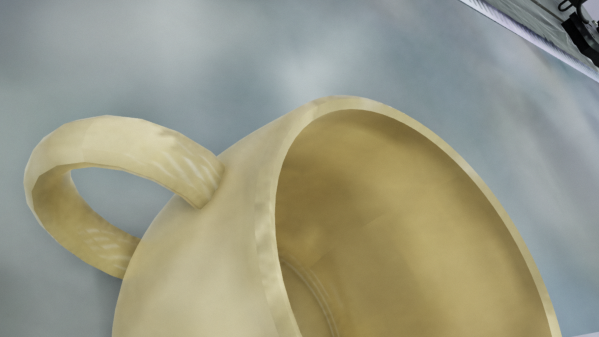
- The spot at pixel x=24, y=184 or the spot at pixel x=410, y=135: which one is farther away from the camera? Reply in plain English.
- Of the two, the spot at pixel x=24, y=184 and the spot at pixel x=410, y=135, the farther is the spot at pixel x=410, y=135.
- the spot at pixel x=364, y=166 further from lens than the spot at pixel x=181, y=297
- yes
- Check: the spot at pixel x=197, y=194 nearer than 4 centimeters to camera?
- no
